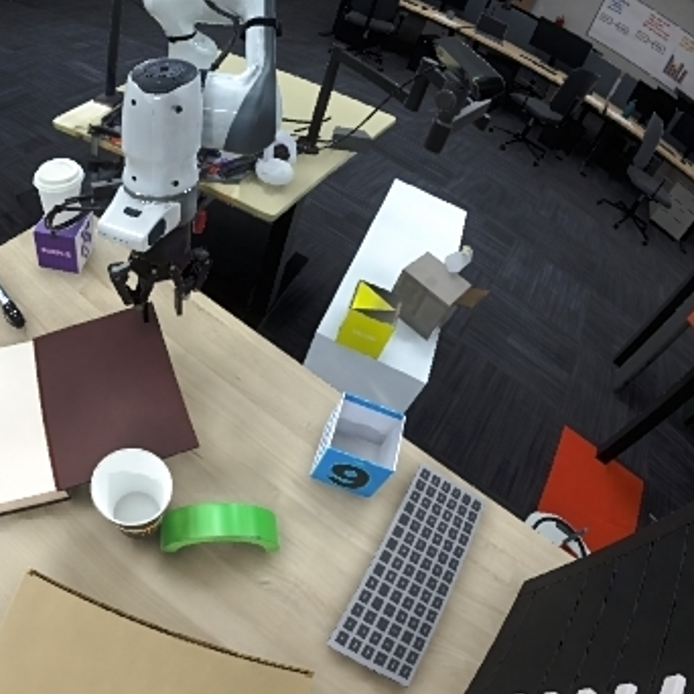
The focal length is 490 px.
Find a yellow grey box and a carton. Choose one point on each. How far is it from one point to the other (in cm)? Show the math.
Yellow grey box: at (376, 329), depth: about 112.1 cm
Carton: at (439, 287), depth: about 120.0 cm
Gap in the image plane: about 20.6 cm
Depth gap = 120.0 - 112.1 = 7.9 cm
Distance = sqrt(gap in the image plane^2 + depth gap^2) = sqrt(20.6^2 + 7.9^2) = 22.1 cm
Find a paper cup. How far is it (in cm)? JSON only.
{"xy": [147, 492], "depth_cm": 58.2}
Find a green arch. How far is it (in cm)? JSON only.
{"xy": [246, 516], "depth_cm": 54.3}
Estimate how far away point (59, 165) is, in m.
0.671
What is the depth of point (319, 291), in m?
2.180
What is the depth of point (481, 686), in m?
0.496
